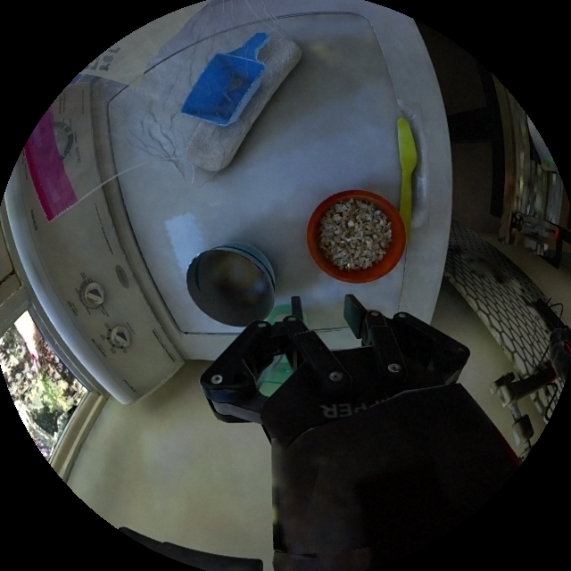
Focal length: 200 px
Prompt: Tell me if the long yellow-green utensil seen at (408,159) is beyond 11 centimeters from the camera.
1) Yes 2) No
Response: 1)

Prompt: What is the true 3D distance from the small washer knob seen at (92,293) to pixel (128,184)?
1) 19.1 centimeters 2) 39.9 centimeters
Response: 1)

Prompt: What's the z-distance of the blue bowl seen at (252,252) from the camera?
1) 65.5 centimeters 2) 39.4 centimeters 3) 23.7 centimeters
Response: 3)

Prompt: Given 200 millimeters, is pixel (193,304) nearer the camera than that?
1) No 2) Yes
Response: 1)

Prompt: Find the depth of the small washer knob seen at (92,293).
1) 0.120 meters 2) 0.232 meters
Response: 2)

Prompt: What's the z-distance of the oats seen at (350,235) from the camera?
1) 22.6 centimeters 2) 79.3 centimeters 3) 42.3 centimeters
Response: 1)

